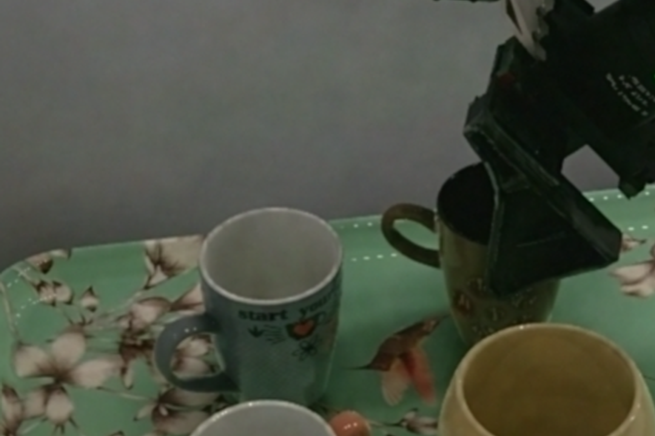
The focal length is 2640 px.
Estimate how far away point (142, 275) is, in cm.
138.1
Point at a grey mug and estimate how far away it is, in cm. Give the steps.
Location: (298, 271)
Edges: (234, 395), (274, 208)
Apparent span = sqrt((274 - 234)**2 + (395 - 208)**2) = 191 px
Actual span ~ 9.3 cm
Distance = focal length * actual span / apparent span = 2640 * 9.3 / 191 = 128.5 cm
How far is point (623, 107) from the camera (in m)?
1.235
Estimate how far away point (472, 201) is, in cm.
134.1
